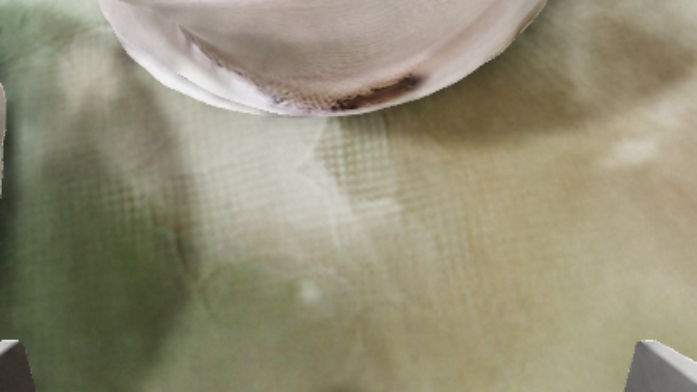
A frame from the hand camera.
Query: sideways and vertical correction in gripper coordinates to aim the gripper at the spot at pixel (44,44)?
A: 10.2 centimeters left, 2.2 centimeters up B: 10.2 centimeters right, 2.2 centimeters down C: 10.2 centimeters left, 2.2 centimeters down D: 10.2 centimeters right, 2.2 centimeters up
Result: A
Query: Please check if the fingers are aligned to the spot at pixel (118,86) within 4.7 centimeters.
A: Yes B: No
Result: B
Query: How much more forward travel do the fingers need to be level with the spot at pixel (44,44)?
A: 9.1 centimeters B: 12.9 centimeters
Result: B
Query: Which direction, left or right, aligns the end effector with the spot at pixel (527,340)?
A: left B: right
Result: B
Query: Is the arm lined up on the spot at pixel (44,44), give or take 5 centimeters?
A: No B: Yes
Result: A
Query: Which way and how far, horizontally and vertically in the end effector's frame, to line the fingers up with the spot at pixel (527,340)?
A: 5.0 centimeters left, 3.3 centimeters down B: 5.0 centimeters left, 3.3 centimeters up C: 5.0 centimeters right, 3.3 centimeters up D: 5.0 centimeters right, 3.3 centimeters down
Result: D
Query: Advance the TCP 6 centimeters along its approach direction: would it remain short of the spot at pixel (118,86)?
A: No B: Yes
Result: B
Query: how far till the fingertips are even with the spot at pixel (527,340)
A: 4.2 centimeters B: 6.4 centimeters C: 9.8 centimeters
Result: A
